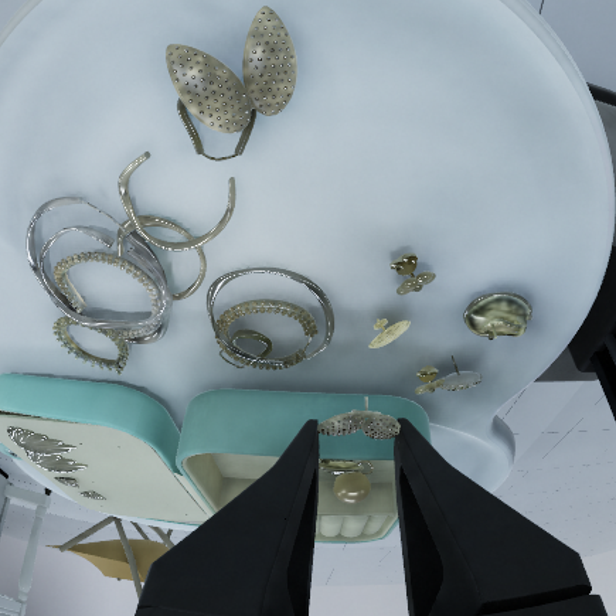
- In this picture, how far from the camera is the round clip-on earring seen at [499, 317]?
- The depth of the round clip-on earring seen at [499, 317] is 122 millimetres.
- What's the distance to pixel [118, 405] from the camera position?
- Seen from the camera, pixel [118, 405] lies at a depth of 156 millimetres.
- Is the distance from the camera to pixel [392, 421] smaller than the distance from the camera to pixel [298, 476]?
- No
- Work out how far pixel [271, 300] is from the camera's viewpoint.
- The depth of pixel [271, 300] is 126 millimetres.
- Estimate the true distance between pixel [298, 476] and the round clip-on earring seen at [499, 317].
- The estimated distance from the round clip-on earring seen at [499, 317] to pixel [298, 476] is 81 millimetres.
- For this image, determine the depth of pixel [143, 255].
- The depth at pixel [143, 255] is 107 millimetres.
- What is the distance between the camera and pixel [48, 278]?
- Along the camera's viewing axis, pixel [48, 278] is 120 millimetres out.
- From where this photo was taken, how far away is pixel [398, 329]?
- The range from the camera to pixel [398, 329] is 127 millimetres.
